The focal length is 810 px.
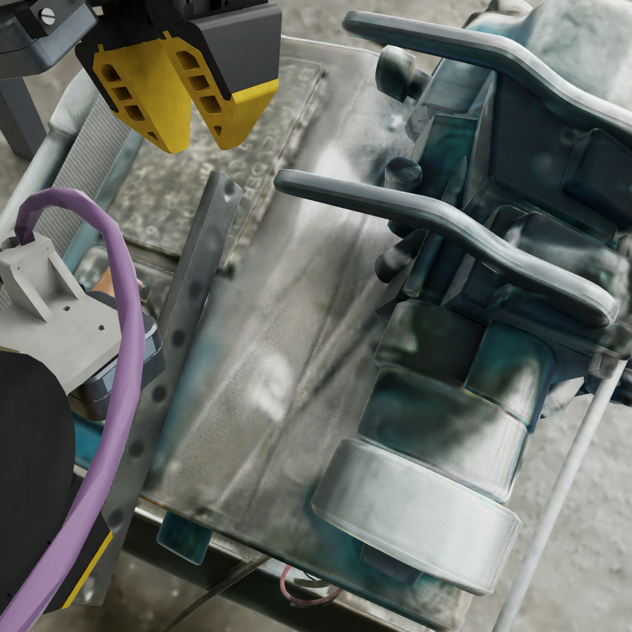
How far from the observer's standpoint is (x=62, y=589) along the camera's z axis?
325mm

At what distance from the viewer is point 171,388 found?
41.5cm

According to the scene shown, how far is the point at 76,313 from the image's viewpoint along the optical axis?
31.2 centimetres

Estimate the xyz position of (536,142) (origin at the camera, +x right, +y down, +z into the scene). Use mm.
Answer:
(89, -70, 327)

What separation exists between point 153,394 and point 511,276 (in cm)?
19.2

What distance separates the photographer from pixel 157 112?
412mm

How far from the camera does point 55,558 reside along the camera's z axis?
0.169 metres

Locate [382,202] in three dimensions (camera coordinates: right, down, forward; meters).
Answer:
(0.024, -0.041, 0.296)

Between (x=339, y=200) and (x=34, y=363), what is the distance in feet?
0.483

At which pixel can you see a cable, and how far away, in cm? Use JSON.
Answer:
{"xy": [247, 571], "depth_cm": 107.2}

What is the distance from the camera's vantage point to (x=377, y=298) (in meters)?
0.436

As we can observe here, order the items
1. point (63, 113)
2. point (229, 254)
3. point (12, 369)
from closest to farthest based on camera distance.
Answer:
point (12, 369)
point (229, 254)
point (63, 113)

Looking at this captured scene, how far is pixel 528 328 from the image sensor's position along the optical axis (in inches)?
12.71

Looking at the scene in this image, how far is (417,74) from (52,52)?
183 mm

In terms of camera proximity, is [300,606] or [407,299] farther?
[300,606]

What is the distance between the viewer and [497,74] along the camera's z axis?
1.069ft

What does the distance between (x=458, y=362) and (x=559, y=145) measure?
9.7 centimetres

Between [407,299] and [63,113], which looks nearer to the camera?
[407,299]
